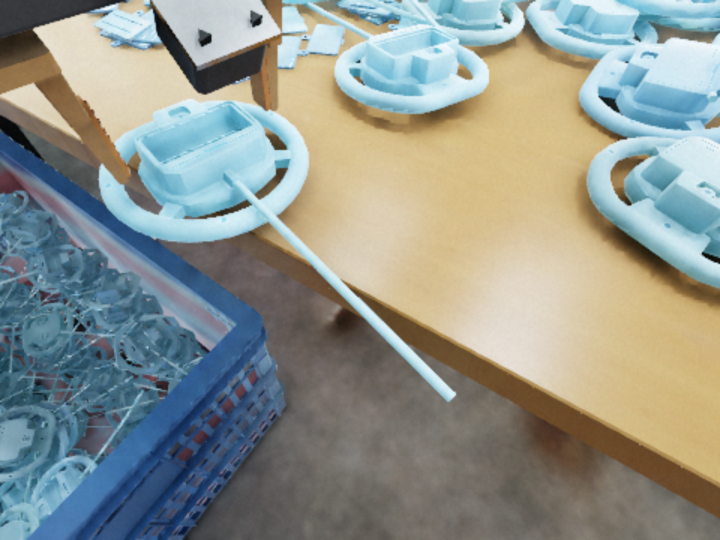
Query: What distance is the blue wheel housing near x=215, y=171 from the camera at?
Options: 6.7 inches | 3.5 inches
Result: 6.7 inches
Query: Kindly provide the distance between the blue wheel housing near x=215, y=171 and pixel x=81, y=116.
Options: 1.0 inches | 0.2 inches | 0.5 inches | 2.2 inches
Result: 2.2 inches
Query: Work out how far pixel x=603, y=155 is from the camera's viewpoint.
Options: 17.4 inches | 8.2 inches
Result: 8.2 inches
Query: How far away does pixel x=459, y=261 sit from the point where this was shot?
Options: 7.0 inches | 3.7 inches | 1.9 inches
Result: 7.0 inches
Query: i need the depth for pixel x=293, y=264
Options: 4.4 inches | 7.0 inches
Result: 7.0 inches
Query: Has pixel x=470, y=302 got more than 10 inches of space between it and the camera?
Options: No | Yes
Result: No
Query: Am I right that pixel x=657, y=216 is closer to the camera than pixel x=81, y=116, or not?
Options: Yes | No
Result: No
